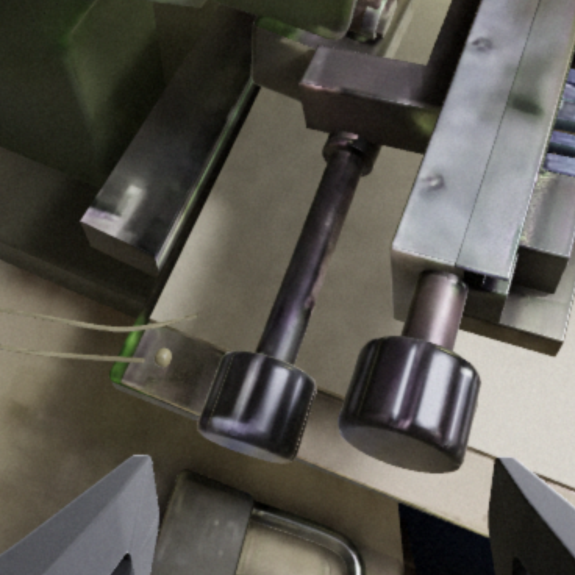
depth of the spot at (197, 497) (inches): 15.3
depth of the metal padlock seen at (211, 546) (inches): 14.9
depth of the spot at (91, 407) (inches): 16.7
